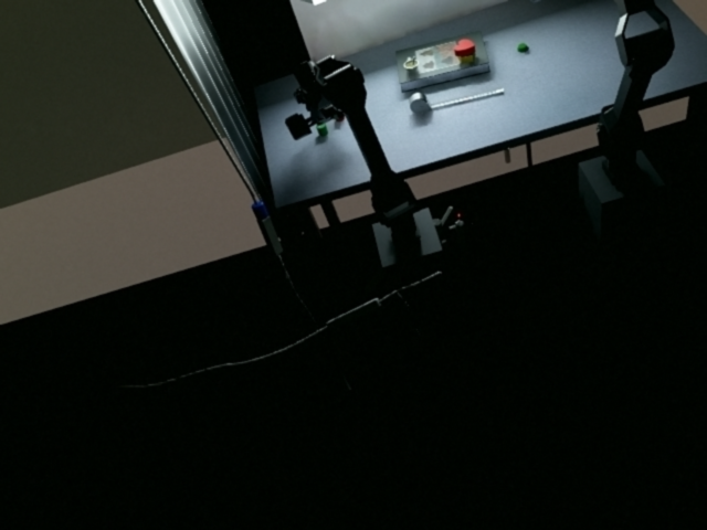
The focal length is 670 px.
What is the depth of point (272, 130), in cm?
194.2
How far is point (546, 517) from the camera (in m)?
1.803
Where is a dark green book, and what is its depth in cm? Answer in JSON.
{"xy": [445, 67], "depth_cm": 186.0}
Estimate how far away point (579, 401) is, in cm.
198.1
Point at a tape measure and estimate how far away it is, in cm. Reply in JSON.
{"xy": [418, 107], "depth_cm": 180.1}
